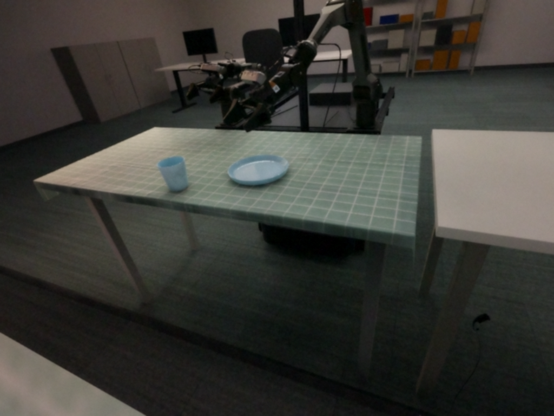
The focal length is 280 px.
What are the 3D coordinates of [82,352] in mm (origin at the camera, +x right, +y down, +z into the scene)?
(-860, 638, 1244)

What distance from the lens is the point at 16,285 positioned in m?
1.654

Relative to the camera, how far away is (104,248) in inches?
73.76

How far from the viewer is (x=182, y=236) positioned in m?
1.897

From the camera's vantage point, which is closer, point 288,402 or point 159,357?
point 288,402

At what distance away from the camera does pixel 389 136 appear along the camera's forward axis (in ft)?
3.273

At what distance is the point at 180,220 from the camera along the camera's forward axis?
2068 millimetres

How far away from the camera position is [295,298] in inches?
53.89

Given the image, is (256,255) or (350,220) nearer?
(350,220)

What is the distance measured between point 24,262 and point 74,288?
0.572 meters

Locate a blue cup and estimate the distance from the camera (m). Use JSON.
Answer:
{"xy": [177, 175], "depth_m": 0.775}

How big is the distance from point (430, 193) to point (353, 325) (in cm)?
128.0

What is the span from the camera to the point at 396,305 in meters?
1.278

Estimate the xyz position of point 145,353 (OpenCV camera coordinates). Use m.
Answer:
(-0.566, 0.624, 1.209)

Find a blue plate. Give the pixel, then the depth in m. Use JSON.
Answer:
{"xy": [250, 174], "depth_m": 0.841}

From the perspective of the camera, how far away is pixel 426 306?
4.128ft

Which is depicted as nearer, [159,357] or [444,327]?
[444,327]

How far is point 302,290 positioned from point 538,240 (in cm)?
103.4

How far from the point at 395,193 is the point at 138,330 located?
1.276 meters
